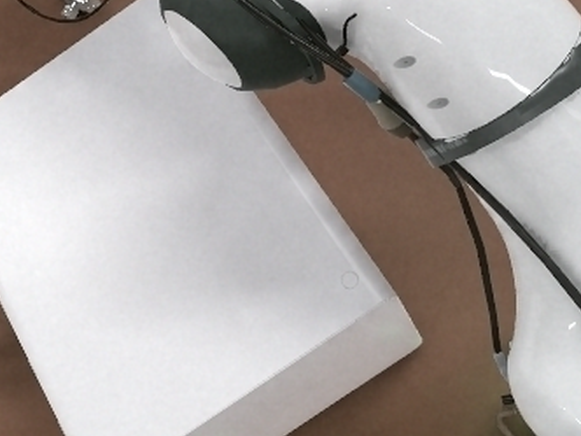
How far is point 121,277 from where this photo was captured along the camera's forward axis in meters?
0.769

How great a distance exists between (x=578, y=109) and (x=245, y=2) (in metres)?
0.191

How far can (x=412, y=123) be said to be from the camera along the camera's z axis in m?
0.558

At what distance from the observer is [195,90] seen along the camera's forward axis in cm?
79.8

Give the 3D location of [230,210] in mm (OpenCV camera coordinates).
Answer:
(-49, -6, 765)

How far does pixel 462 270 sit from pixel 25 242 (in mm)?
458

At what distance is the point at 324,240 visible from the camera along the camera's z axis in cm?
74.3

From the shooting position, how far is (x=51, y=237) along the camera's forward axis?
79.1cm

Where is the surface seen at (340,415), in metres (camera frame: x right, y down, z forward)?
(0.049, 0.201, 0.998)

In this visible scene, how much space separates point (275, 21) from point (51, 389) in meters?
0.383

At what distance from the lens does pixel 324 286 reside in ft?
2.411

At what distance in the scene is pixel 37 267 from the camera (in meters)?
0.787

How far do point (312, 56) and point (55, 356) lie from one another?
36.1 cm

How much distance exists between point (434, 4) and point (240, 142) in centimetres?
30.7

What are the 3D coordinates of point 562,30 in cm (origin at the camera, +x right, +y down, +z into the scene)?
(14.5, -10.1, 51.7)

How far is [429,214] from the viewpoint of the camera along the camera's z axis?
1.031 meters

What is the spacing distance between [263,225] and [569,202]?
0.908 feet

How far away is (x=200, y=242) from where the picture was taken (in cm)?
76.3
